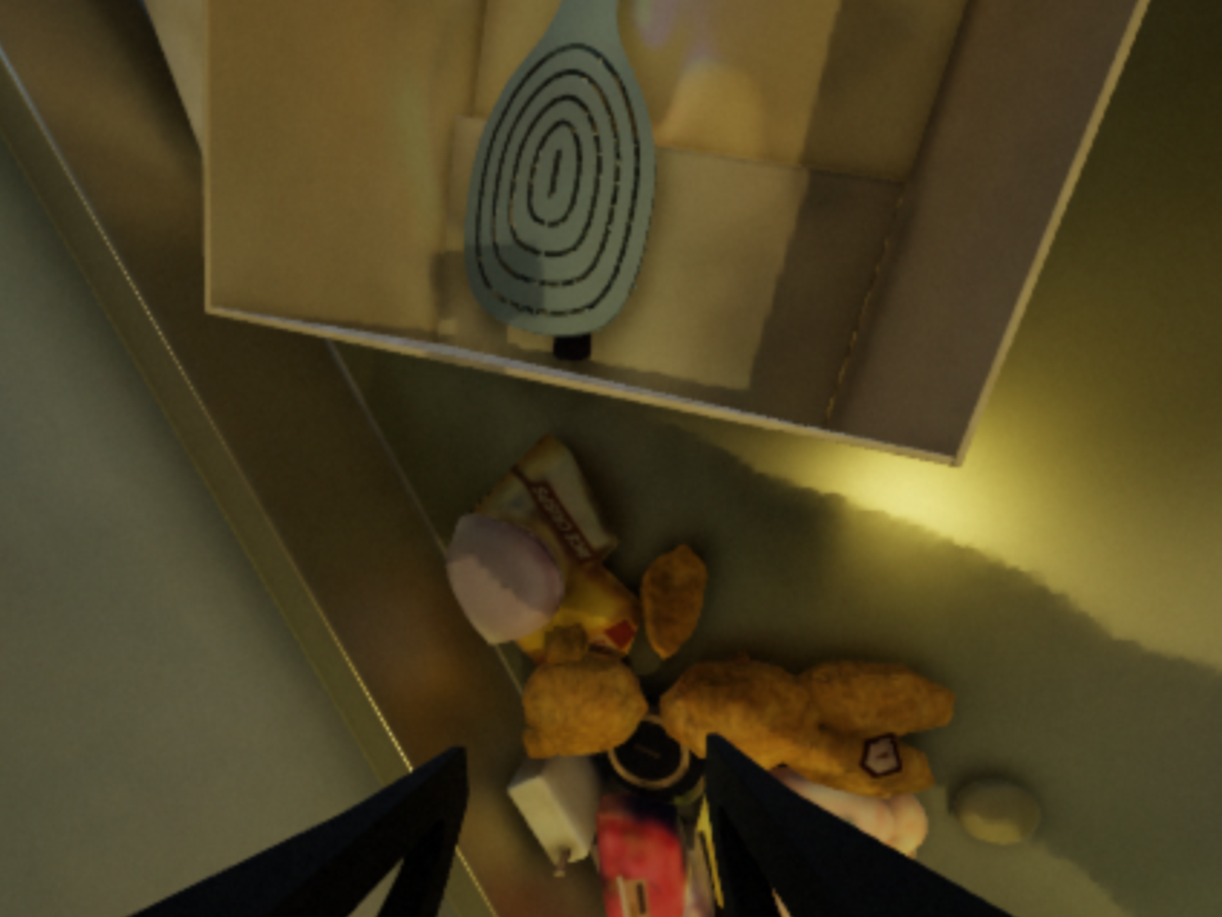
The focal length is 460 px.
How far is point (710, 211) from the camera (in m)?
0.203
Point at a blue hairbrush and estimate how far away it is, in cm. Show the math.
Position in the image: (546, 113)
Opposite edges: (481, 135), (653, 156)
Span in the image = √((653 - 481)² + (156 - 135)²) = 173 px
True span ≈ 7.8 cm
Distance = focal length × true span / span in the image = 460 × 7.8 / 173 = 20.7 cm
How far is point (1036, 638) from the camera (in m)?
0.245
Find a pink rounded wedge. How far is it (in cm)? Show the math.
Position in the image: (528, 595)
Opposite edges: (473, 513), (532, 632)
Span in the image = √((532 - 473)² + (632 - 513)²) = 133 px
True span ≈ 7.2 cm
Distance = focal length × true span / span in the image = 460 × 7.2 / 133 = 24.9 cm
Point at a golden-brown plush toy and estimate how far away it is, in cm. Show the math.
Position in the image: (822, 736)
Opposite edges: (660, 714), (908, 732)
Span in the image = √((908 - 660)² + (732 - 714)²) = 249 px
True span ≈ 13.0 cm
Distance = focal length × true span / span in the image = 460 × 13.0 / 249 = 24.0 cm
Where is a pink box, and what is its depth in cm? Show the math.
Position in the image: (638, 898)
Opposite edges: (599, 877), (691, 870)
Span in the image = √((691 - 599)² + (877 - 870)²) = 92 px
True span ≈ 5.4 cm
Distance = focal length × true span / span in the image = 460 × 5.4 / 92 = 27.0 cm
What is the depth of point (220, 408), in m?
0.211
